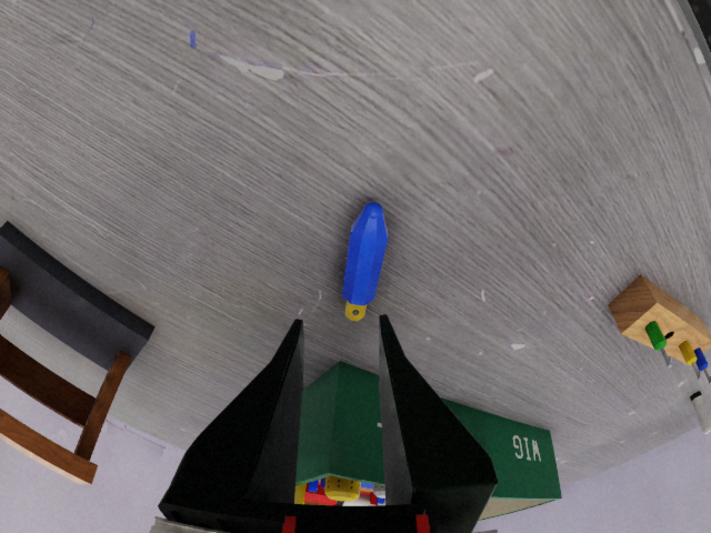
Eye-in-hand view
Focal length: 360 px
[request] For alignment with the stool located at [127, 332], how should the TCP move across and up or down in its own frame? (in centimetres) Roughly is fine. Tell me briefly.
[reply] Move the gripper 17 centimetres left and 5 centimetres down.
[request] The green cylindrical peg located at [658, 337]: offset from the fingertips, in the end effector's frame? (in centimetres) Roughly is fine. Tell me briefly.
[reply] Go 19 centimetres right, 2 centimetres down and 2 centimetres forward.
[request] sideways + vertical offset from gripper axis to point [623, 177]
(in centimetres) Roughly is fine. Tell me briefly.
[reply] It's 14 centimetres right and 7 centimetres up.
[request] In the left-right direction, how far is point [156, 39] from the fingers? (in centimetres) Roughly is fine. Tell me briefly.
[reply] Measured left/right from the fingertips, point [156, 39] sits 8 centimetres left.
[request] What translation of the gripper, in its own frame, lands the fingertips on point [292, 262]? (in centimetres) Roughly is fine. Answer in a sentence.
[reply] Move the gripper 3 centimetres left, 1 centimetre up and 6 centimetres forward.
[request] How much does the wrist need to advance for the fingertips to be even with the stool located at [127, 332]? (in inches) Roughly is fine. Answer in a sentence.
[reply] Projected onto the approach axis, the distance from the fingertips to the stool located at [127, 332] comes to 3 inches.
